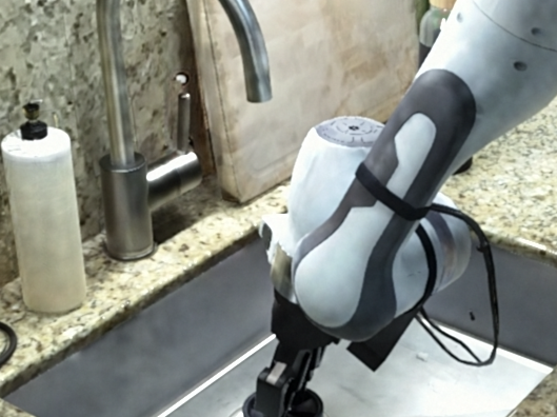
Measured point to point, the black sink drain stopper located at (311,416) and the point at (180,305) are 18 centimetres apart.
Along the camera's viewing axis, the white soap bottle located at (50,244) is 122 centimetres out.
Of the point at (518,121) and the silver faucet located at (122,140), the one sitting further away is the silver faucet located at (122,140).
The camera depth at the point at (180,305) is 134 centimetres.
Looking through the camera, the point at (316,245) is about 104 centimetres away.
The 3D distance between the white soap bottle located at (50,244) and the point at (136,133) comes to 22 centimetres.
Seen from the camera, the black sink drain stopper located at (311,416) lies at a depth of 131 centimetres.
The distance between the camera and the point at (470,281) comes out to 144 centimetres.
